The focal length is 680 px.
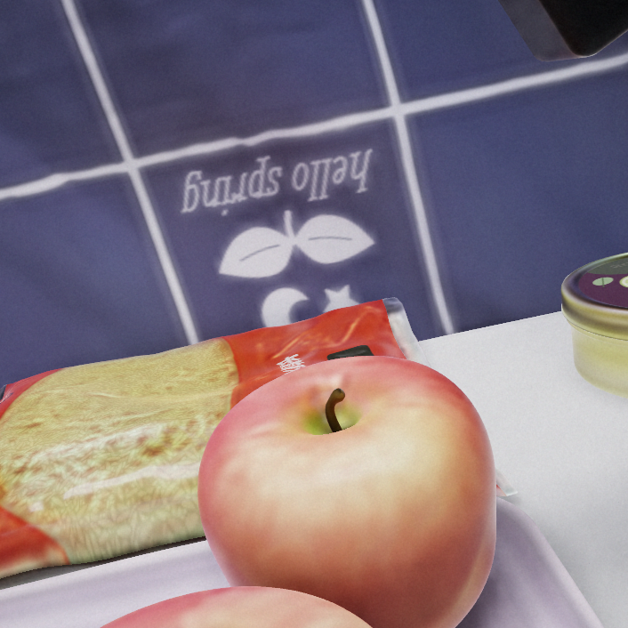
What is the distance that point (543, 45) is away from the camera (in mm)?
143

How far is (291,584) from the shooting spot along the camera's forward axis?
0.151 m

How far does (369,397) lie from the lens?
0.180 metres

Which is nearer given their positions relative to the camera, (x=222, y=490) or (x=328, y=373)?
(x=222, y=490)

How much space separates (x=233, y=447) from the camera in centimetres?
16.9

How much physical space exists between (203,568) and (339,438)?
92 millimetres

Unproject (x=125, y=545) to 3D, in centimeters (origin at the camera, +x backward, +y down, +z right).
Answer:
(-23.3, 7.9, -6.4)

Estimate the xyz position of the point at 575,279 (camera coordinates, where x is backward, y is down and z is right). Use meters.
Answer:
(-0.321, -0.016, 0.127)

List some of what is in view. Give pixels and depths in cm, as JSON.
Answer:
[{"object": "red apple", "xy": [374, 498], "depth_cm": 14.7}]

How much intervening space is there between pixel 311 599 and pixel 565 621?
0.085 metres

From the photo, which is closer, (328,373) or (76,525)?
(328,373)

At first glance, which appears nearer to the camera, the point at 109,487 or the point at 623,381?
the point at 109,487

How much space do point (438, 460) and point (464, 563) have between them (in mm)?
27

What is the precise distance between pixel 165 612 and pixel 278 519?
1.36 inches

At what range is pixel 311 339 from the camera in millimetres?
354

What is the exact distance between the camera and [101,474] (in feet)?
0.795

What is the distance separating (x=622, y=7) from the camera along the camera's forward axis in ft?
0.391

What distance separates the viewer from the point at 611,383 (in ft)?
0.954
